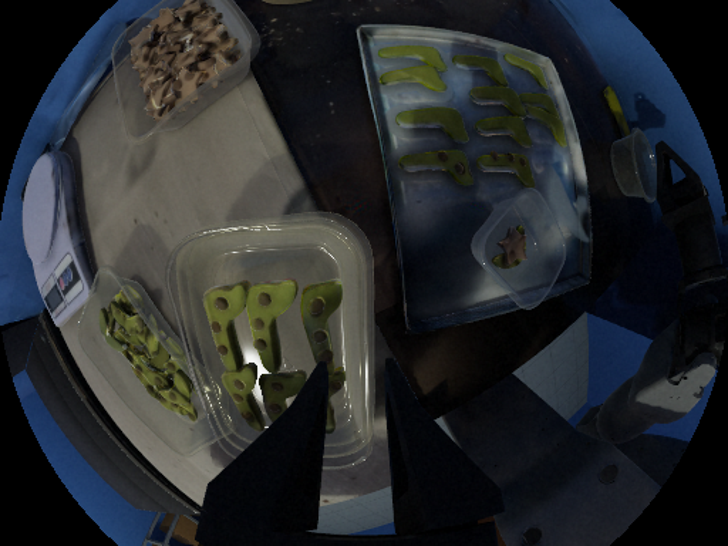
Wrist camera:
Prompt: From the jaws, how far left or right is the clear box near (238,246)?
Response: 79 millimetres to the left

Prompt: From the jaws, how far left or right is the green cookie near (313,322)?
Response: 28 millimetres to the left

Prompt: From the jaws, how far left or right is the white kitchen scale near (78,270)?
Response: 313 millimetres to the left

